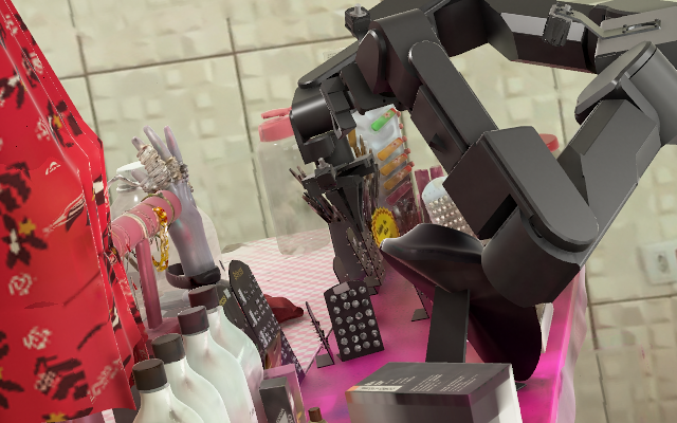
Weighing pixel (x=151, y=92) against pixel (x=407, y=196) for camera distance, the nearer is pixel (x=407, y=196).
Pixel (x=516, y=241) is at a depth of 7.6 ft.
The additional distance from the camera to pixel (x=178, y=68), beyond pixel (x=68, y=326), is 7.3 ft.
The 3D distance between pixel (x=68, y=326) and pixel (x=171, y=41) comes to 7.4 ft.
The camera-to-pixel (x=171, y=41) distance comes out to 14.4 ft.
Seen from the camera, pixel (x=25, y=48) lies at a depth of 7.4 ft.
